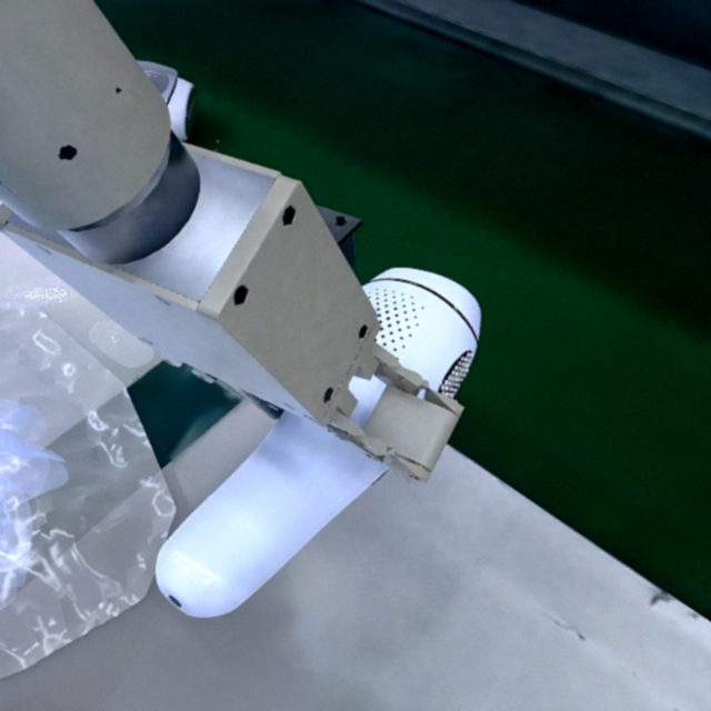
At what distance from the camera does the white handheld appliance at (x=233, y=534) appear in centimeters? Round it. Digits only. 30
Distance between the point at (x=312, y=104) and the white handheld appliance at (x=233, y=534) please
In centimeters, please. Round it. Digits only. 52
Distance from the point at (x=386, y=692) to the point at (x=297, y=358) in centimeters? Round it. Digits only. 21
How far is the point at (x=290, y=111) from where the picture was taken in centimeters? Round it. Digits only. 71
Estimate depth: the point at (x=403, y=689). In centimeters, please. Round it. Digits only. 36
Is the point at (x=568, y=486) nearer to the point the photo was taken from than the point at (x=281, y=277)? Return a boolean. false
